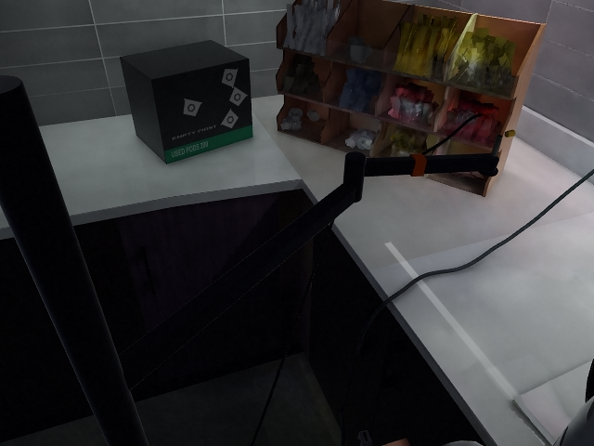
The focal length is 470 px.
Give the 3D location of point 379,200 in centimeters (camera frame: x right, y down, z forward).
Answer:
(21.6, -6.0, 123.5)

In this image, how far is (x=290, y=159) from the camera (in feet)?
4.608

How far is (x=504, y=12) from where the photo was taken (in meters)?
1.504

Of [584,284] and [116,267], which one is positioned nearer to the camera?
[584,284]

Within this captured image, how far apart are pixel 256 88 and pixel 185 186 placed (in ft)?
2.115

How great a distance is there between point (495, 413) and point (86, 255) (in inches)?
40.81

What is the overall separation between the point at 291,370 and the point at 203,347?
388mm

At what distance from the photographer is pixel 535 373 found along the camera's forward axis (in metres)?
0.814

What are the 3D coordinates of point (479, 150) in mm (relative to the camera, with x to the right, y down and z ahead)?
(531, -212, 1369)

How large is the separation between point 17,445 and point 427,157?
5.419 ft

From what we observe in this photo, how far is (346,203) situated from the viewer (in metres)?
0.715

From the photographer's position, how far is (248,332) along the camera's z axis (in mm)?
1666

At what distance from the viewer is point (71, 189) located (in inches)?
49.73

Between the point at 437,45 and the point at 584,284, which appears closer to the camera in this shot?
the point at 584,284

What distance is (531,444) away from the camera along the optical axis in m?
0.712

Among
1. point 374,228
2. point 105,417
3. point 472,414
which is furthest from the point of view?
point 374,228

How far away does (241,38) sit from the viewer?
163.5cm

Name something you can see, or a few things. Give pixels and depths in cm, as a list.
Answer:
- black carton (203,104): 134.7 cm
- white paper sheet (540,426): 73.0 cm
- yellow packets (427,31): 116.8 cm
- power cord (358,346): 95.4 cm
